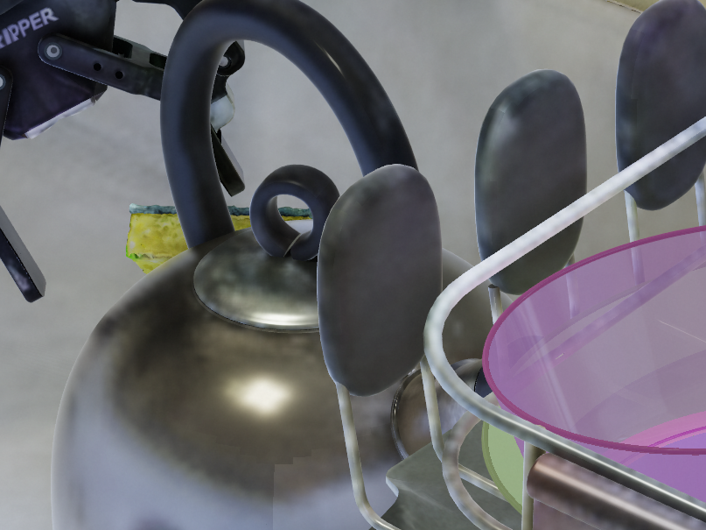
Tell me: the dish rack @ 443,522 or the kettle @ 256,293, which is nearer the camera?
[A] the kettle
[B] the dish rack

[B]

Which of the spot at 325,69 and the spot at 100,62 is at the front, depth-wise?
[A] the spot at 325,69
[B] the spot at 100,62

[A]

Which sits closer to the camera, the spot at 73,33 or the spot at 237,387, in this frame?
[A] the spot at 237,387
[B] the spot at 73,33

[A]

